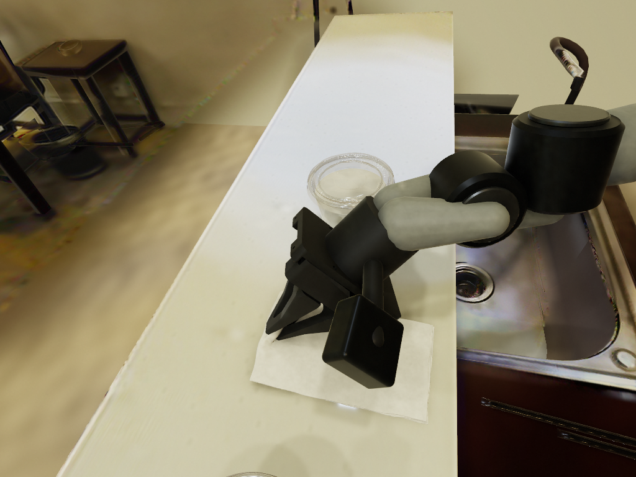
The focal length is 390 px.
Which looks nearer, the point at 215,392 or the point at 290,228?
the point at 215,392

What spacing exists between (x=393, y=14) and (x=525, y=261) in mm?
668

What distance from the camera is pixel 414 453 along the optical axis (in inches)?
11.24

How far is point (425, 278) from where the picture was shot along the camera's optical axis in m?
0.39

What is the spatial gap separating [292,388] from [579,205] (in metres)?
0.25

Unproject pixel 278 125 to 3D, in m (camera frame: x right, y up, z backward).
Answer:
(-0.064, 0.185, -0.634)

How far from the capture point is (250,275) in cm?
41.9

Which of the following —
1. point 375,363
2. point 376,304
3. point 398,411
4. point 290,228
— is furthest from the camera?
point 290,228

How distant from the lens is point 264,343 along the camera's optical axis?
340 millimetres

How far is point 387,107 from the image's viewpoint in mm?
638

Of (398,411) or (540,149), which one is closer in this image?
(540,149)

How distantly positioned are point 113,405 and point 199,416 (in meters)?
0.08

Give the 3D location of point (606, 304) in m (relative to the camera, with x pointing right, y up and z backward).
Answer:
(0.469, -0.107, -0.633)

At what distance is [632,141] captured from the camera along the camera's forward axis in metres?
0.25

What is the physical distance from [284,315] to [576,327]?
2.156 ft

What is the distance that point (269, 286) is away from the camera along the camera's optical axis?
40.6cm

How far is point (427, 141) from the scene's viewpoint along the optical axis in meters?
0.56
